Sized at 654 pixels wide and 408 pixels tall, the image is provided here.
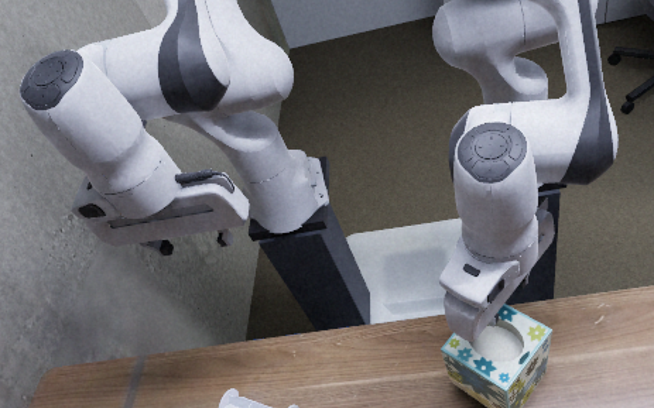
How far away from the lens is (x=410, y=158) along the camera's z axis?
7.976 feet

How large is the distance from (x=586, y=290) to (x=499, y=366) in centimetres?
125.7

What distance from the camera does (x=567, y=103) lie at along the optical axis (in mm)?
550

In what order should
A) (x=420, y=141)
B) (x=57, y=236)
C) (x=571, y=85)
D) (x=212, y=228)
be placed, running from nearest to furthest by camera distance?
(x=571, y=85) < (x=212, y=228) < (x=57, y=236) < (x=420, y=141)

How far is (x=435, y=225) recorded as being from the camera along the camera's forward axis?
1.661m

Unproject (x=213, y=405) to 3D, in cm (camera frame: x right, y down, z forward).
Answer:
(-19.7, 35.6, 91.5)

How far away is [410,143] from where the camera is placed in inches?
98.53

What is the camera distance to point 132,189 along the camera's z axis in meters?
0.603

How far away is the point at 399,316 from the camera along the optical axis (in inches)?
58.77

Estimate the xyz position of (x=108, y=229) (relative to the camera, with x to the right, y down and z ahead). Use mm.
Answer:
(-280, 34, 698)

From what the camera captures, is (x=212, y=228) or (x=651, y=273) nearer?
(x=212, y=228)

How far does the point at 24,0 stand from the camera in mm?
1263

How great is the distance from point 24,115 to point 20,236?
10.59 inches

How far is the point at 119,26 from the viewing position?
5.274ft

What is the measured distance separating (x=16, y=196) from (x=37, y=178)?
0.250 feet

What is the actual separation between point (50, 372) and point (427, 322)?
76.5 centimetres
